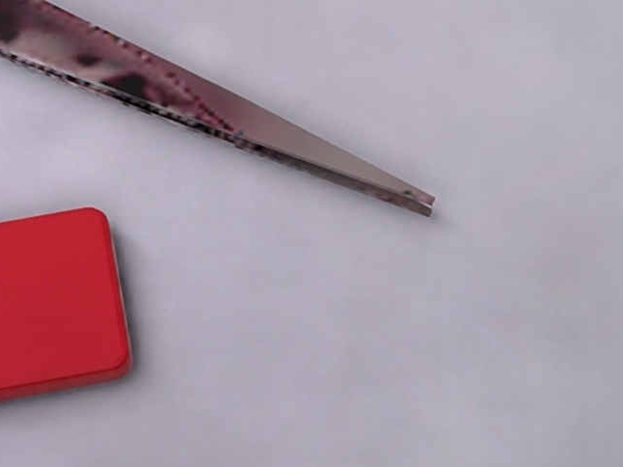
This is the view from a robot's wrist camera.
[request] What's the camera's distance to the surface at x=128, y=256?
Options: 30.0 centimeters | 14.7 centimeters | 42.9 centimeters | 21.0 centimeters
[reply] 21.0 centimeters
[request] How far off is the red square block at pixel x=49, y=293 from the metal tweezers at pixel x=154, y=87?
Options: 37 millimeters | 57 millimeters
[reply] 37 millimeters
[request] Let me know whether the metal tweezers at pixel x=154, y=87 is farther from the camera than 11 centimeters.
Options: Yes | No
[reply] Yes
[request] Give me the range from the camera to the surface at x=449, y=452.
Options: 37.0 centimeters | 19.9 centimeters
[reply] 19.9 centimeters
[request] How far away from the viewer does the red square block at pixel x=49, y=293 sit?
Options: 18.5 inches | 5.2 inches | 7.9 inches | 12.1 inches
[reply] 7.9 inches
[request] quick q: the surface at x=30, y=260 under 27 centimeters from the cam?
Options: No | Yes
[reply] Yes
